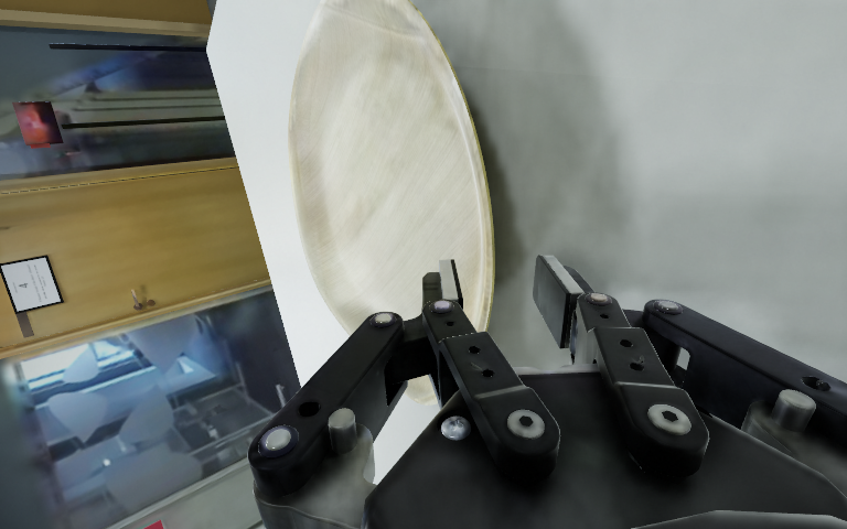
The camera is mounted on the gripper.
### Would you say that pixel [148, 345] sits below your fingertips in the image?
Yes.

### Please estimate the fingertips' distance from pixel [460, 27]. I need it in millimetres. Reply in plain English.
It measures 121 mm.

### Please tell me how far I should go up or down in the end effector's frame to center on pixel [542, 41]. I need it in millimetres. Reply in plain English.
It's 91 mm up.

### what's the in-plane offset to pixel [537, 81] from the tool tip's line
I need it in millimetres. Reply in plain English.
18 mm right and 76 mm up in the tool frame.

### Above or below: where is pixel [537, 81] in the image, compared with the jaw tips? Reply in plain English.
In the image, pixel [537, 81] is above the jaw tips.

